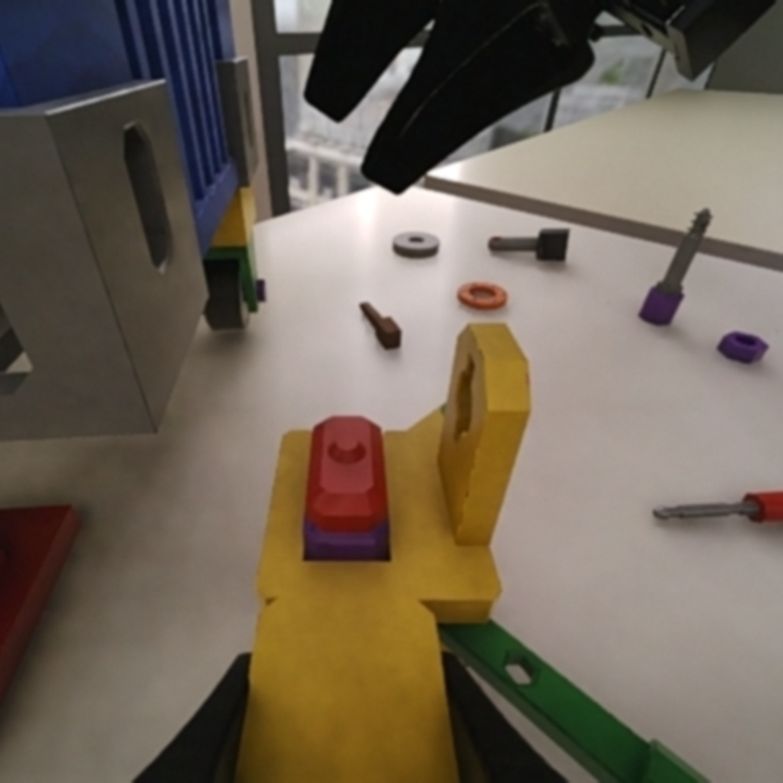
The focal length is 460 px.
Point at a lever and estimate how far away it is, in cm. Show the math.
Pixel: (628, 751)
Edges: (548, 737), (582, 690)
Size in pixels = √((582 - 548)² + (737 - 690)²) = 58 px
Real size ≈ 1.4 cm
Depth = focal length × real size / size in pixels = 460 × 1.4 / 58 = 11.1 cm
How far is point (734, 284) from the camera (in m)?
0.40
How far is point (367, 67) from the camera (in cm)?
18.5
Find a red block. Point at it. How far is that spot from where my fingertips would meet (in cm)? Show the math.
Where the fingertips would meet: at (345, 685), depth ≈ 11.6 cm
Red block: at (335, 451), depth ≈ 12.9 cm
Forward = object depth - fingertip depth = 12.9 - 11.6 = 1.3 cm
Right of the fingertips ≈ -0.3 cm
Down from the fingertips ≈ -5.8 cm
Straight-line distance = √(forward² + right² + down²) = √(1.3² + (-0.3)² + (-5.8)²) = 6.0 cm
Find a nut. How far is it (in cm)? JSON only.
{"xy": [744, 351], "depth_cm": 30.2}
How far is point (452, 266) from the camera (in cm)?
43.1
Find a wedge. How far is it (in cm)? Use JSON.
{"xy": [379, 322], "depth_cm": 32.3}
